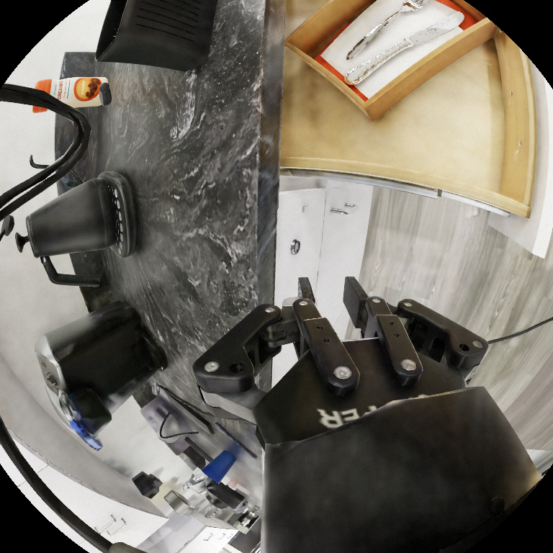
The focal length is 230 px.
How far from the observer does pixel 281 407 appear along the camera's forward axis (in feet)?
0.211

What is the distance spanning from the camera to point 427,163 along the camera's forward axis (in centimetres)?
22.2

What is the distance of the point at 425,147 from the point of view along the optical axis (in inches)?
8.46

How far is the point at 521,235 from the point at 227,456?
3.032 feet

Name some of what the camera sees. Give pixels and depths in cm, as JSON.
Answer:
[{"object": "fork", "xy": [358, 50], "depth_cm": 18.4}, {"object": "wooden box", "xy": [325, 20], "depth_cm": 16.2}, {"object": "black kettle", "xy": [56, 229], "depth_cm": 24.7}, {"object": "white paper", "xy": [379, 45], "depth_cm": 16.9}, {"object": "table knife", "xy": [369, 67], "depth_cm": 18.9}]

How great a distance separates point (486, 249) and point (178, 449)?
1.556m

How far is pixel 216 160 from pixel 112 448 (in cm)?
123.9

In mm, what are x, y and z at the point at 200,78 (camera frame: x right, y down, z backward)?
(-84, -218, -178)

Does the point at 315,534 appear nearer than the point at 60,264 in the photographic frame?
Yes

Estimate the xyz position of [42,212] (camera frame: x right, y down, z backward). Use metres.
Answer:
(-0.386, -0.106, -0.228)

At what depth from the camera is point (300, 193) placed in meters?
0.292

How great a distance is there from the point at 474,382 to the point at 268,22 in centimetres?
159.7

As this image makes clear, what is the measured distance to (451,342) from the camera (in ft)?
0.267

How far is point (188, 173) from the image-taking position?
23.7 cm

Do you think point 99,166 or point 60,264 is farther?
point 60,264

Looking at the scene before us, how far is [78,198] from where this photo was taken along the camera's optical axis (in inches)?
10.68

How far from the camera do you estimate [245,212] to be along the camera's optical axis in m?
0.215

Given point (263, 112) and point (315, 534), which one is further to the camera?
point (263, 112)
